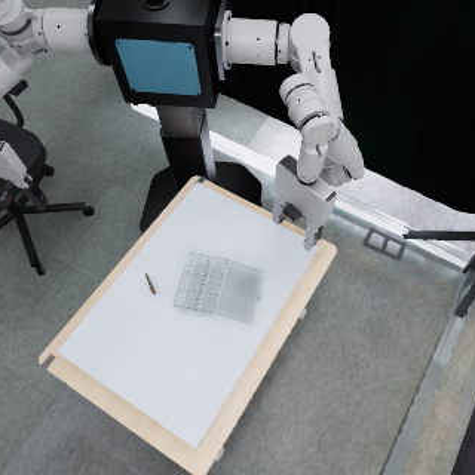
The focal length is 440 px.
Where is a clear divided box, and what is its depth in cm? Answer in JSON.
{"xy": [221, 288], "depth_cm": 131.8}
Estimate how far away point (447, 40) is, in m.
1.618
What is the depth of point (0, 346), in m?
1.909
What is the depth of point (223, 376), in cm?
123.3
